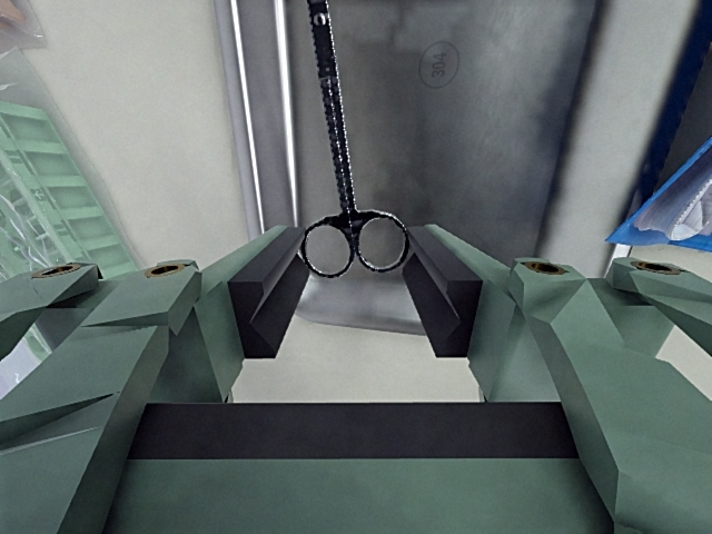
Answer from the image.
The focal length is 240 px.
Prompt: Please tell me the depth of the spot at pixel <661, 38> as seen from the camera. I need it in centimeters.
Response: 9.9 centimeters.

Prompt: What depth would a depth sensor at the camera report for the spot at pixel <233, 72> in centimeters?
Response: 13.0 centimeters.

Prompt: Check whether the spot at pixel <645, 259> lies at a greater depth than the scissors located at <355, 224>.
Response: Yes.

